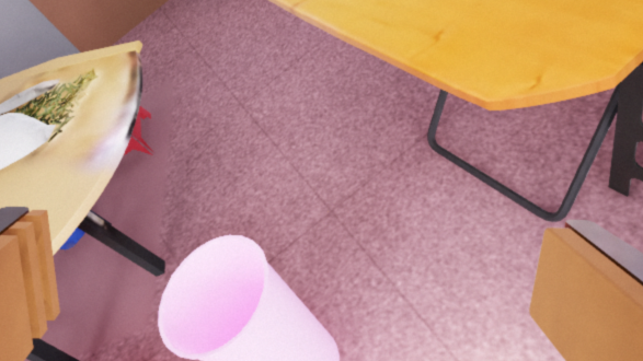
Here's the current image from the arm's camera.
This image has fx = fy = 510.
[request] Compare the depth of pixel (536, 316) and pixel (612, 186); which is closer to the camera?
[reply] pixel (536, 316)
[request] whether pixel (46, 66) is farther from the viewer than pixel (550, 246)
Reply YES or NO.
[reply] YES
[request] What's the z-distance of pixel (539, 299) from the camera, in millimeters?
[reply] 74 mm
[request] How far away from the viewer does pixel (567, 306) sit, in millimeters?
[reply] 67 mm
